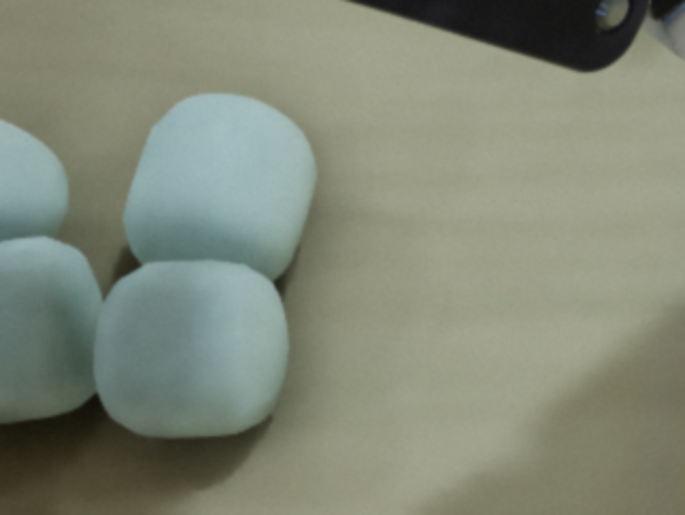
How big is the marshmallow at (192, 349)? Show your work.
Actual size: about 2.6 cm
Edge pixels: (93, 349), (288, 349)
Size in pixels = 288 - 93 = 195 px
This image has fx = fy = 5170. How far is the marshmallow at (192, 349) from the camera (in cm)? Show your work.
Distance from the camera = focal length * actual size / size in pixels = 5170 * 2.6 / 195 = 68.9 cm
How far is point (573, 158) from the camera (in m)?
0.709
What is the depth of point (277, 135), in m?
0.705
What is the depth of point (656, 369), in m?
0.681
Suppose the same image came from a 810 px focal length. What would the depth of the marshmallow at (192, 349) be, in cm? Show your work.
Distance from the camera = focal length * actual size / size in pixels = 810 * 2.6 / 195 = 10.8 cm
